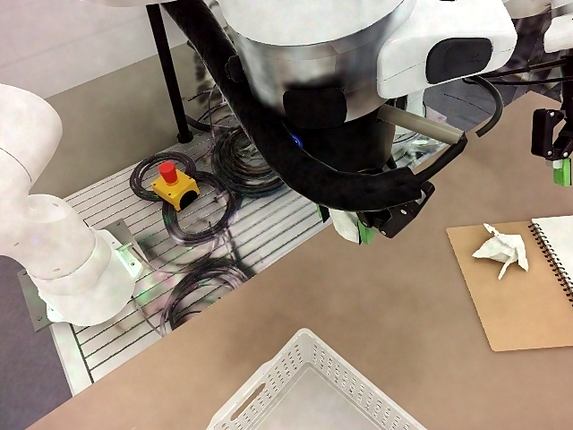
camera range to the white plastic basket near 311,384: 51.6 cm
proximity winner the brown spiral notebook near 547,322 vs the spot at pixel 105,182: the brown spiral notebook near 547,322
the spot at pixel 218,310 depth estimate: 59.9 cm
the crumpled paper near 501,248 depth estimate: 58.4 cm
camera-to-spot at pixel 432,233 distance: 65.6 cm
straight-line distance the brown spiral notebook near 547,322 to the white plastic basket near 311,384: 33.8 cm
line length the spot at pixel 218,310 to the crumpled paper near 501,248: 43.7 cm
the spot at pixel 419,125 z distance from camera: 19.8 cm
